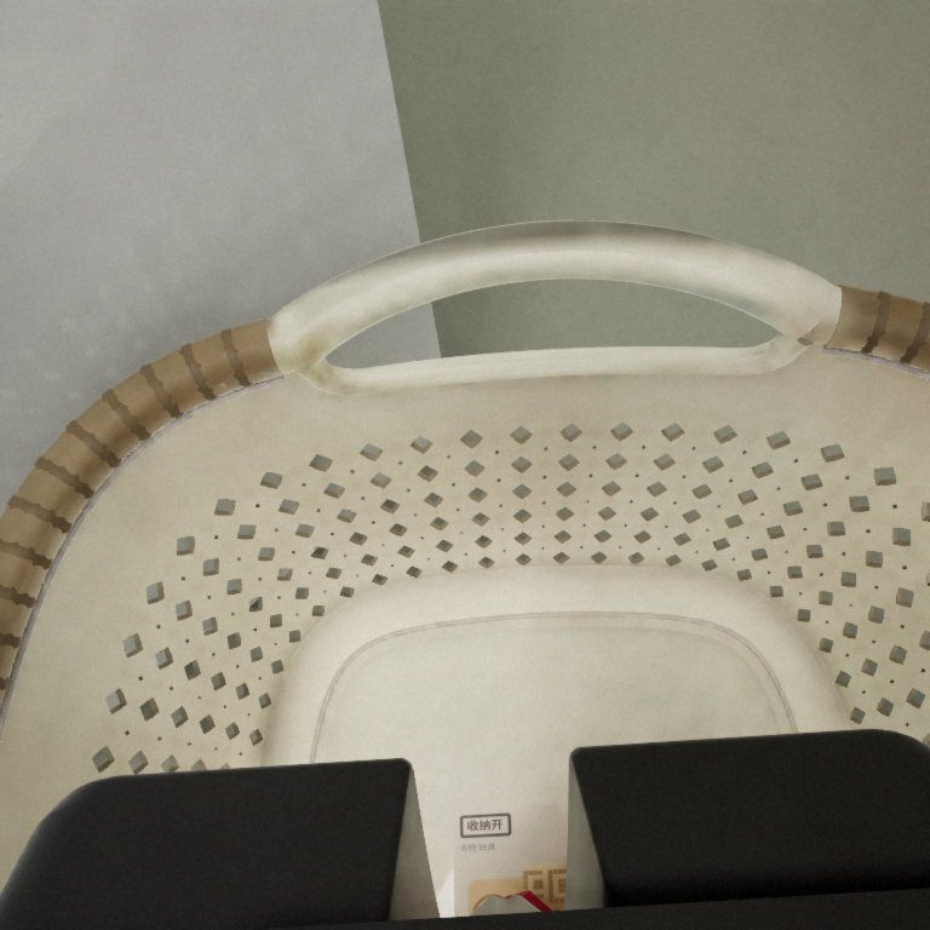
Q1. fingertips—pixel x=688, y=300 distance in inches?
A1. about 14.7 in

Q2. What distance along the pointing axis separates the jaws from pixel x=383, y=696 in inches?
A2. about 5.7 in

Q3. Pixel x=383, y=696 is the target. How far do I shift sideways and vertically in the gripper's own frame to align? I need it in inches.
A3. left by 1.2 in / down by 2.6 in

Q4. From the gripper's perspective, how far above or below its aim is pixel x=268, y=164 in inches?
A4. up by 4.1 in

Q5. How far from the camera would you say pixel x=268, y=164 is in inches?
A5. about 8.4 in

